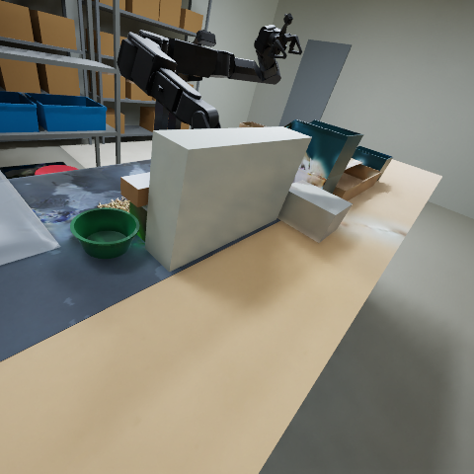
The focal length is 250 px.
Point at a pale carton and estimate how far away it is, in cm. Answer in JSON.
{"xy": [317, 207], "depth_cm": 59.8}
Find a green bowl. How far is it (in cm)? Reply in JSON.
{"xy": [89, 228], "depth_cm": 47.3}
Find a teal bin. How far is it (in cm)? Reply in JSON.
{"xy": [364, 155], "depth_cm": 112.6}
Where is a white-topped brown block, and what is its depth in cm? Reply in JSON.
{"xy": [136, 196], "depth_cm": 40.5}
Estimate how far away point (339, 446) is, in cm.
115.5
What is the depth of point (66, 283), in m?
0.382
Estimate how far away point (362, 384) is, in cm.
142.6
